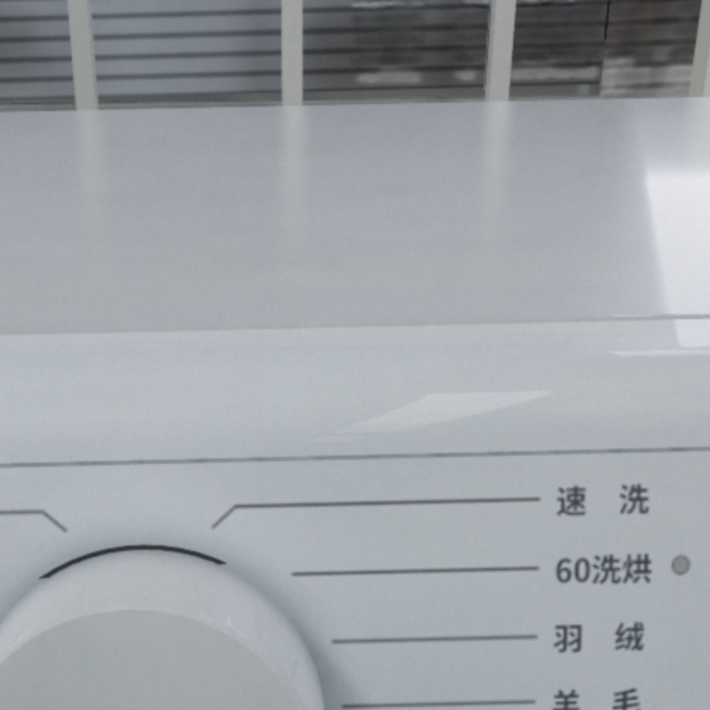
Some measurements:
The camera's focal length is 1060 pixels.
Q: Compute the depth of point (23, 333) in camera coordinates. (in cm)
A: Point (23, 333) sits about 17.9 centimetres away.
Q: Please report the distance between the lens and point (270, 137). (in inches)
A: 18.2 inches from the camera.
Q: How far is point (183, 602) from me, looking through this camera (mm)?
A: Estimated at 137 millimetres.
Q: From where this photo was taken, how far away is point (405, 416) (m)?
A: I'd say 0.160 metres.
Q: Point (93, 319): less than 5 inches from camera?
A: No
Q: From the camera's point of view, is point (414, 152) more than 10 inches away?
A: Yes
